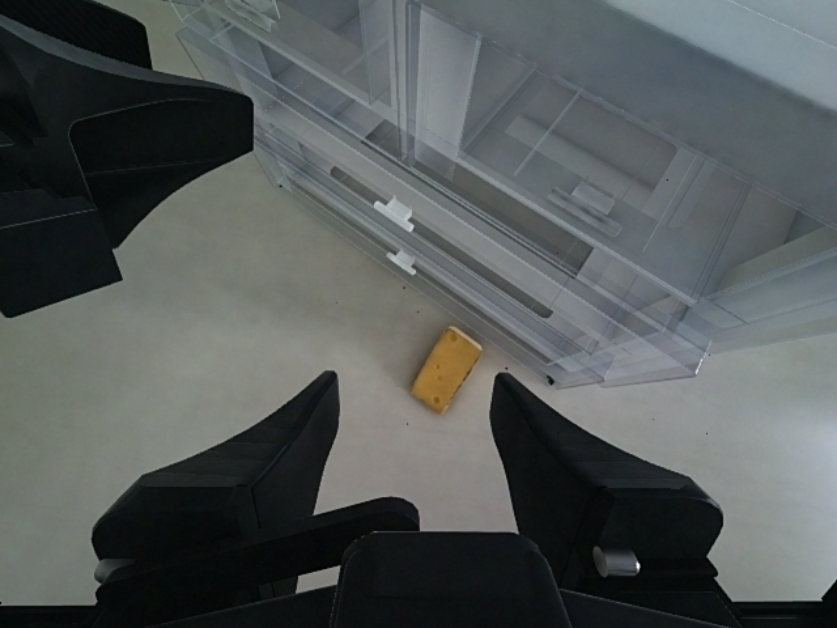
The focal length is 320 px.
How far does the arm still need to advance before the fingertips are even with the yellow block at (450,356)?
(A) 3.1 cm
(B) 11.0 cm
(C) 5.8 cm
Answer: (B)
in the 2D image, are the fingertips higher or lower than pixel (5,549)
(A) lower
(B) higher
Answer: (B)
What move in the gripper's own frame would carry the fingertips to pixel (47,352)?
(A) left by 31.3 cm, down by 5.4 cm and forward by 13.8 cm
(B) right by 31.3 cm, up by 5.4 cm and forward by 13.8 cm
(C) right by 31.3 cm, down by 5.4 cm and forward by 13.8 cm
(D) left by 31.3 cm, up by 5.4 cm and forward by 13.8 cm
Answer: (A)
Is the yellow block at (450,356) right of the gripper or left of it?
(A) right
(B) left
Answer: (A)
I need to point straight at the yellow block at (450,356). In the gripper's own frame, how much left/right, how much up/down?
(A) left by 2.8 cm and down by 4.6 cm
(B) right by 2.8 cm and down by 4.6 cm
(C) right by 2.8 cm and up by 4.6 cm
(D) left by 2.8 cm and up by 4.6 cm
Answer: (B)
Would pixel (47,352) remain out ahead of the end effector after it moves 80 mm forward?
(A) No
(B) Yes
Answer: (B)
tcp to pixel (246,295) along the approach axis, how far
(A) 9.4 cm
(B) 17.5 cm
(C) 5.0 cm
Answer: (B)
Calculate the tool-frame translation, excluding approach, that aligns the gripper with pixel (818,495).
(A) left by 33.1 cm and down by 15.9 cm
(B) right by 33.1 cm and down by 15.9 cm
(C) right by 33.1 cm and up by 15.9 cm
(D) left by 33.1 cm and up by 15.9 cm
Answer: (B)
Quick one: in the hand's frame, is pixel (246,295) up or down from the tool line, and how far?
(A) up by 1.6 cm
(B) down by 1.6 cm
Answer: (B)
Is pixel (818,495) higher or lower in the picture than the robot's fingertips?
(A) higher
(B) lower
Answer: (B)
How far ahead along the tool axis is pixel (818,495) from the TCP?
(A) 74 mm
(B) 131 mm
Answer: (A)
